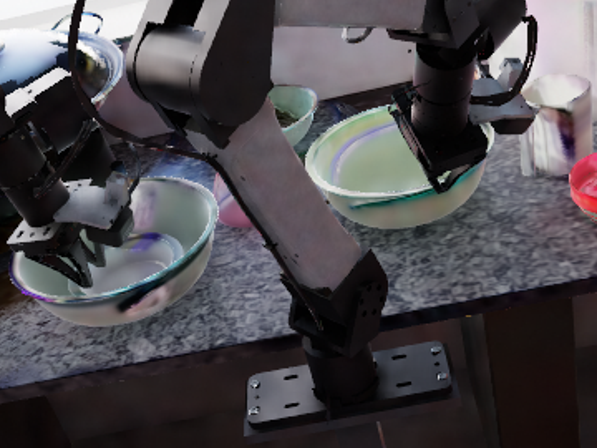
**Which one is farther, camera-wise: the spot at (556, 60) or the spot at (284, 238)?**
That would be the spot at (556, 60).

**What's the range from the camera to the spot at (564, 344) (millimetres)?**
The spot at (564, 344) sits about 1206mm away.

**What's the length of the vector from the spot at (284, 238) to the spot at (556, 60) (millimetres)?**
Around 579mm.

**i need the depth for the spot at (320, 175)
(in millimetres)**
The camera is 1142mm from the spot at (320, 175).

